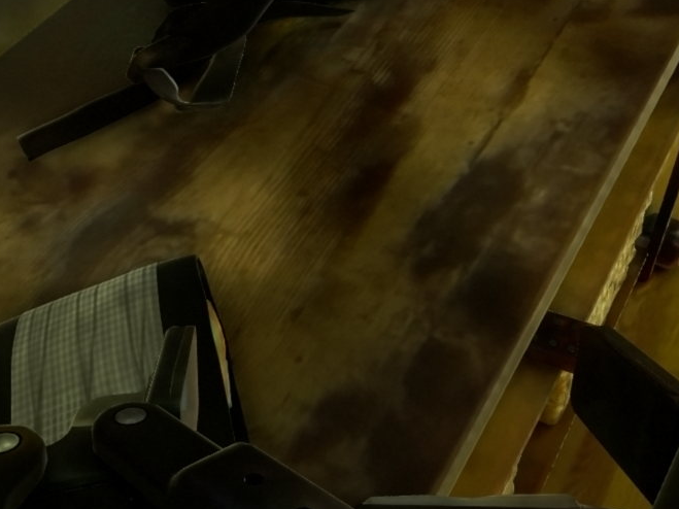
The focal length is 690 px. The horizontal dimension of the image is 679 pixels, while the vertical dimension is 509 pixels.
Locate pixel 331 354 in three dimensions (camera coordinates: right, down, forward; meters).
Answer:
(-0.003, 0.036, 0.247)

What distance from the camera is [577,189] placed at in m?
0.277

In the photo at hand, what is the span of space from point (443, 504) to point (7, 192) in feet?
0.986

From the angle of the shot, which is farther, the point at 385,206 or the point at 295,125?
the point at 295,125

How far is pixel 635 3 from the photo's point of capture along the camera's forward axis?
0.343 meters

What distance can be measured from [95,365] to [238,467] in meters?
0.152

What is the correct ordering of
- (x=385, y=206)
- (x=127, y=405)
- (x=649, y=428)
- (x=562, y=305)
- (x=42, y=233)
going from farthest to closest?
(x=562, y=305) > (x=42, y=233) > (x=385, y=206) > (x=649, y=428) > (x=127, y=405)

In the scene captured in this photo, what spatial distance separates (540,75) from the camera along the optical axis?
32.1cm

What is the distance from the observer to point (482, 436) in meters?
0.543

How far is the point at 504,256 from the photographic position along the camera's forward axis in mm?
262

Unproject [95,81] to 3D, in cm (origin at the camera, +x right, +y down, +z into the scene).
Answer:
(-13.7, -9.7, 37.5)

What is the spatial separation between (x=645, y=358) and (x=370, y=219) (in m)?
0.153

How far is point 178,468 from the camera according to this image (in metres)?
0.093

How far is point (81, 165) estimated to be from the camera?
333 millimetres

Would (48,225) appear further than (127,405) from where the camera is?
Yes

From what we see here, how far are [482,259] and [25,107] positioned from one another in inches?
10.49

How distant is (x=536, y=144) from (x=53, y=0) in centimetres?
34.6

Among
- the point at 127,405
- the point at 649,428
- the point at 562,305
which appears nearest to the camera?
the point at 127,405

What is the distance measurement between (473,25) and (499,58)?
0.100 ft

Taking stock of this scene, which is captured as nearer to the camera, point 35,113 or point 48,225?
point 48,225

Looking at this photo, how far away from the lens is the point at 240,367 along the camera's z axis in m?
0.249

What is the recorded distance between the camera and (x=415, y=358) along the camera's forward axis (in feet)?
0.791

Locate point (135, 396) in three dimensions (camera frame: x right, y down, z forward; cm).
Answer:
(-3.7, 2.6, 12.2)
